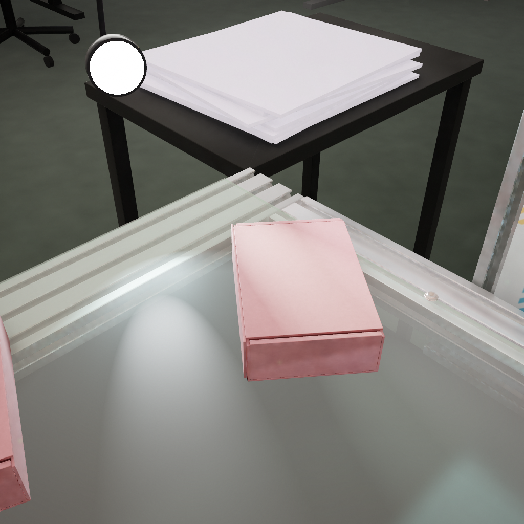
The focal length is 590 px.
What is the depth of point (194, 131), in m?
0.811
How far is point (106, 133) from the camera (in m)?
0.989
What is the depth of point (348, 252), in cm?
49.6
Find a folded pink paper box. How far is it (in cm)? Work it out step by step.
Pixel: (281, 286)
Edges: (237, 302), (370, 292)
Span in the image = √((370 - 237)² + (302 - 292)²) = 133 px
Actual span ≈ 10.4 cm
Depth = focal length · actual span / span in the image = 590 · 10.4 / 133 = 46.1 cm
